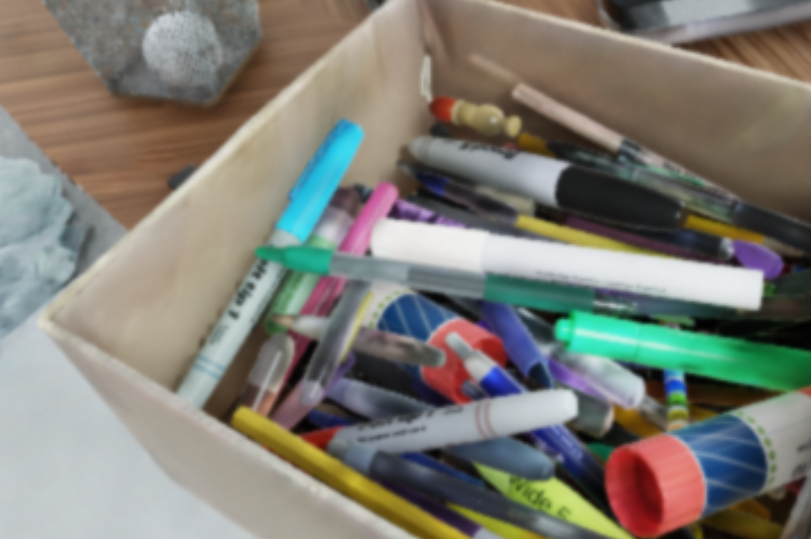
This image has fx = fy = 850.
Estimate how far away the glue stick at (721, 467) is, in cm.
24.8
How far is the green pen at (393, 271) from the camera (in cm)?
31.1
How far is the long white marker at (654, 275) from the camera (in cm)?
30.6
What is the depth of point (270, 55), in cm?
52.0
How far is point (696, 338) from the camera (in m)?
0.308
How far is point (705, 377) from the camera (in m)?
0.320
